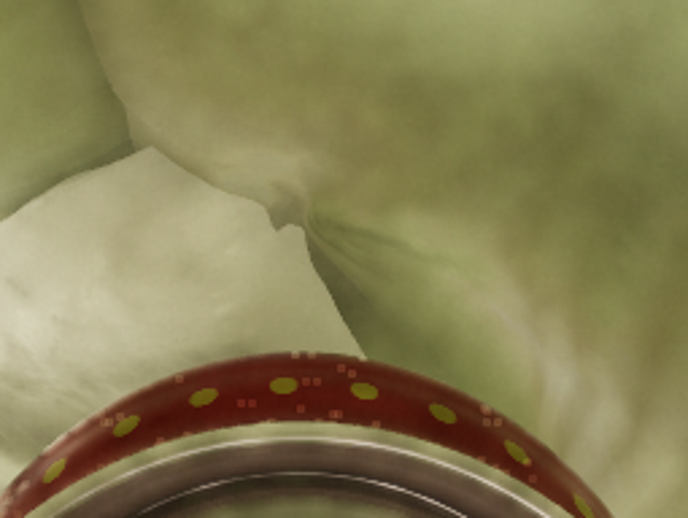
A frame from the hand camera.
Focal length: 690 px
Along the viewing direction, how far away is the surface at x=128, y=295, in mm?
158 millimetres
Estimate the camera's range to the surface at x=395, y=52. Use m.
0.09 metres
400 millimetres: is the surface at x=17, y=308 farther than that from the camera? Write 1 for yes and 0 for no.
0
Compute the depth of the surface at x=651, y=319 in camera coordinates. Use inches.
4 inches
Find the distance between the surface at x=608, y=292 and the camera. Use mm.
98 millimetres
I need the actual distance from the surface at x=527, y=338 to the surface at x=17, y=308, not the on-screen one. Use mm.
110 millimetres
